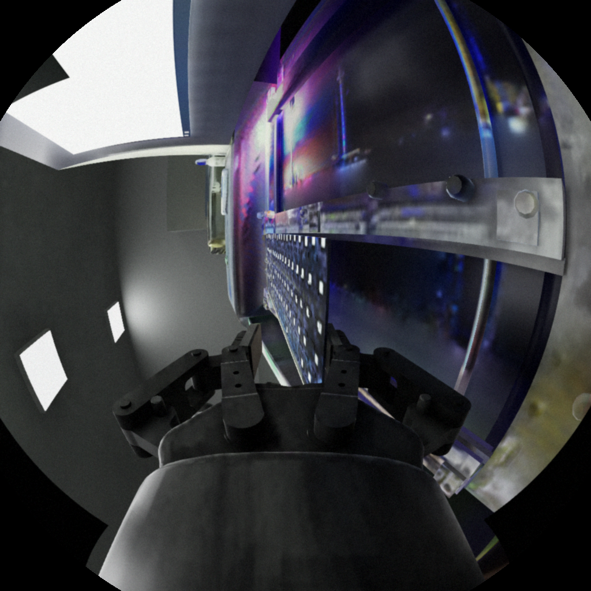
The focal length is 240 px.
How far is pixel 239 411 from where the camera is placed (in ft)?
0.201

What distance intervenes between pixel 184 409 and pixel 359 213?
186 millimetres

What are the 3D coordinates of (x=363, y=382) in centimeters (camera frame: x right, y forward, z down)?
(3.5, 11.2, 4.5)

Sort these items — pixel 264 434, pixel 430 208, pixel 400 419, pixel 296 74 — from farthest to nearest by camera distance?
pixel 296 74, pixel 430 208, pixel 400 419, pixel 264 434

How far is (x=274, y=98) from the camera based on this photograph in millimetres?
360

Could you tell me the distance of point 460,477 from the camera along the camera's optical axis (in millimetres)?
94

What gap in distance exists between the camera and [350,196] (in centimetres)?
19.4

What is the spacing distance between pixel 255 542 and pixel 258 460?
1.3 centimetres

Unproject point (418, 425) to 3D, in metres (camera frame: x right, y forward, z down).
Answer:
(0.044, 0.068, 0.047)

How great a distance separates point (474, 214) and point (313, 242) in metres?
0.096

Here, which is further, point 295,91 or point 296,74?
point 295,91

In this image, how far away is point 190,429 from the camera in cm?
6.1

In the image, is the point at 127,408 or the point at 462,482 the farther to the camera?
the point at 462,482

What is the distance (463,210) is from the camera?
0.323ft

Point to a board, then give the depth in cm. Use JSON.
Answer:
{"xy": [295, 265], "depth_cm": 20.0}

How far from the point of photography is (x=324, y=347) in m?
0.133

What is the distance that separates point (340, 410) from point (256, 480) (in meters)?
0.043

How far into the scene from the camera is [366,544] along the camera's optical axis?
1.5 centimetres
